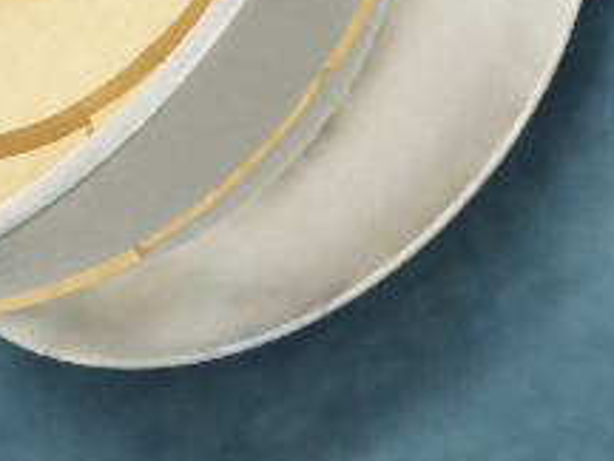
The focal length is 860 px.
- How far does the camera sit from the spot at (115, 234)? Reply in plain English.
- Roughly 9.5 cm.
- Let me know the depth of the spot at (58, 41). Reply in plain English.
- Looks like 10.9 cm.
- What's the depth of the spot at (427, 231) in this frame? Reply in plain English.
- The spot at (427, 231) sits about 11.4 cm away.
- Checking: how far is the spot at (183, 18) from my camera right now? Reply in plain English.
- That's 10.4 cm.
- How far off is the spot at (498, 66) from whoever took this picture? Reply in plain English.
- Maybe 12.3 cm.
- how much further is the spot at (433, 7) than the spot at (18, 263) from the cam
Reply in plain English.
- About 4.1 cm further away.
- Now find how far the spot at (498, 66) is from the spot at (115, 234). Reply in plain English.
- About 6.1 cm.
